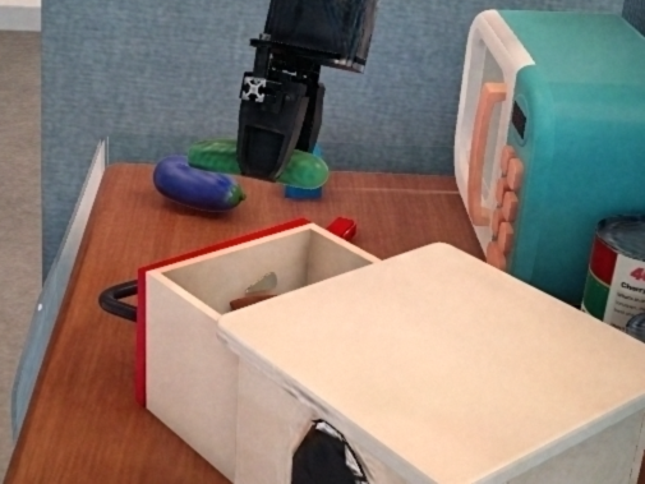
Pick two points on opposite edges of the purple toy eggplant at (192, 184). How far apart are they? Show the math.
Physical size: about 7.0 cm
Edges: (155, 167), (237, 205)
Apparent size = sqrt((237 - 155)^2 + (205 - 167)^2) = 90 px
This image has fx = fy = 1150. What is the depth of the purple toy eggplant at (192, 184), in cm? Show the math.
Distance from the camera = focal length * physical size / apparent size = 1150 * 7.0 / 90 = 89.4 cm
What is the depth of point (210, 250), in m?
0.626
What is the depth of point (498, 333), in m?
0.518
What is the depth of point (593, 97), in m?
0.690
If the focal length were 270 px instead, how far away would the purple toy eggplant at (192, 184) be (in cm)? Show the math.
Distance from the camera = focal length * physical size / apparent size = 270 * 7.0 / 90 = 21.0 cm
